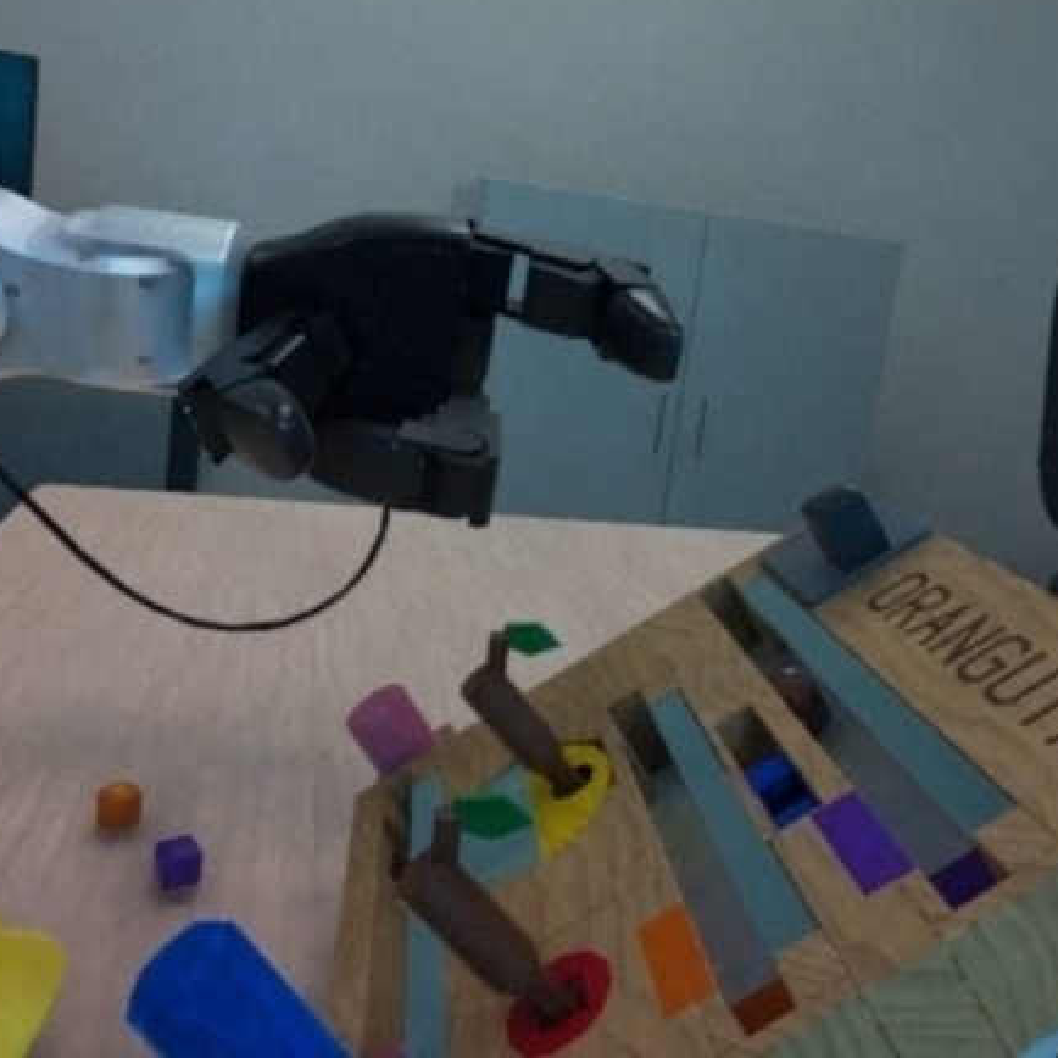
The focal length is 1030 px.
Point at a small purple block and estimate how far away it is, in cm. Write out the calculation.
Pixel: (186, 856)
Edges: (151, 869), (204, 857)
Apparent span = sqrt((204 - 151)^2 + (869 - 857)^2) = 54 px
True span: about 1.8 cm
Distance = focal length * true span / apparent span = 1030 * 1.8 / 54 = 34.3 cm
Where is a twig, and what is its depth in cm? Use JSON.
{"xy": [449, 912], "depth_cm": 17.7}
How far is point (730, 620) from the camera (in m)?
0.315
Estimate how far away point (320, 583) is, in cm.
71.2
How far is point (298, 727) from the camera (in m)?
0.495
